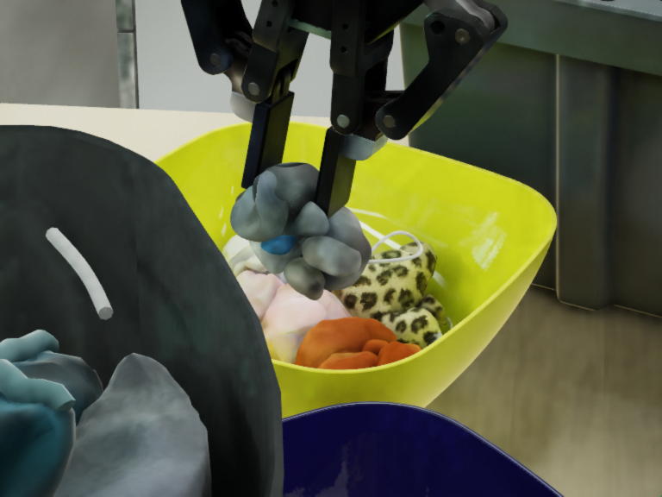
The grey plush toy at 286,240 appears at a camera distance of 90.9cm.
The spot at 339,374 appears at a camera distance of 94.7cm.
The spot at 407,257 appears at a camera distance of 95.2cm.
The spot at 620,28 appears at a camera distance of 104.9cm.
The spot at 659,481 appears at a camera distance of 102.3cm.
